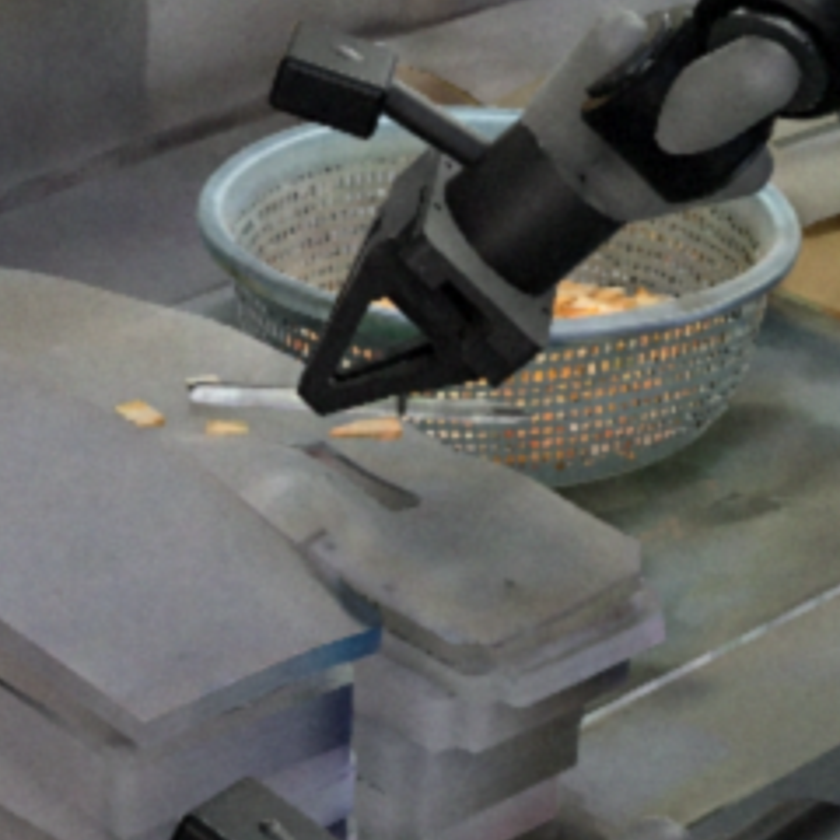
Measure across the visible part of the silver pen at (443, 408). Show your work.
True size: about 6.4 cm
Endpoints: (368, 404), (534, 414)
Size in pixels = sqrt((534 - 368)^2 + (414 - 404)^2) = 166 px
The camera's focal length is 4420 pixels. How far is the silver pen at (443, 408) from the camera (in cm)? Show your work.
Distance from the camera = focal length * true size / size in pixels = 4420 * 6.4 / 166 = 170.4 cm
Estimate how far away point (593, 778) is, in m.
1.73
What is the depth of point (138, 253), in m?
2.18
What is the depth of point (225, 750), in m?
1.46
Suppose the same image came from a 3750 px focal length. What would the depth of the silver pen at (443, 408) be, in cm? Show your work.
Distance from the camera = focal length * true size / size in pixels = 3750 * 6.4 / 166 = 144.6 cm
